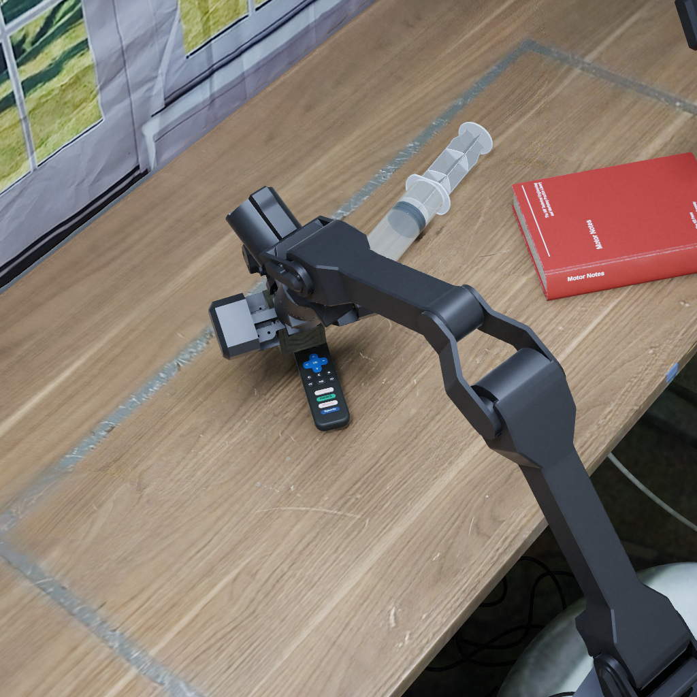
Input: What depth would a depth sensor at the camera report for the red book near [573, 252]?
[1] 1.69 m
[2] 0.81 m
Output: [1] 1.69 m
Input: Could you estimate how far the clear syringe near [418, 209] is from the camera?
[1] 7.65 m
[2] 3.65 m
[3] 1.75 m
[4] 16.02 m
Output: [3] 1.75 m
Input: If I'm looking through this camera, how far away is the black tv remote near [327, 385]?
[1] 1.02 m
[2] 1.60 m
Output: [2] 1.60 m
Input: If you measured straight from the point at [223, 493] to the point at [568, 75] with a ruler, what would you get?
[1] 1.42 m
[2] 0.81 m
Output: [2] 0.81 m
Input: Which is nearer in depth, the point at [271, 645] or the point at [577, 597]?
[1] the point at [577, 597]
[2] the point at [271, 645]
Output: [2] the point at [271, 645]
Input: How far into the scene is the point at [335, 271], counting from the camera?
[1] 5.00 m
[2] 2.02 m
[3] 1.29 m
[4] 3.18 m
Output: [3] 1.29 m
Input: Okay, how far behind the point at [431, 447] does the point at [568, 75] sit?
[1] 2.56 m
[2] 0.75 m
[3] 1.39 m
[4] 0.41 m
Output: [4] 0.41 m
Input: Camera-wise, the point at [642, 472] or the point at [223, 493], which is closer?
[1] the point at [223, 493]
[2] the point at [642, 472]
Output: [1] the point at [223, 493]
